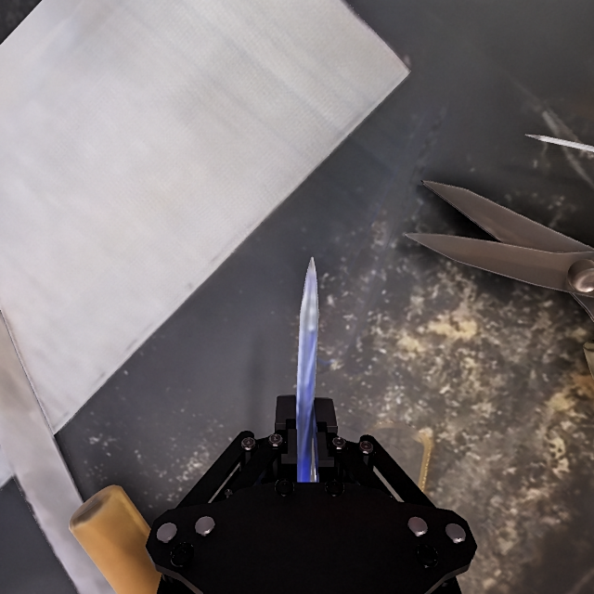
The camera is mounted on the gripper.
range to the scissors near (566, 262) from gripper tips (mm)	137
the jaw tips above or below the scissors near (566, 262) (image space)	below
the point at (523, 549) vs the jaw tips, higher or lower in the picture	lower
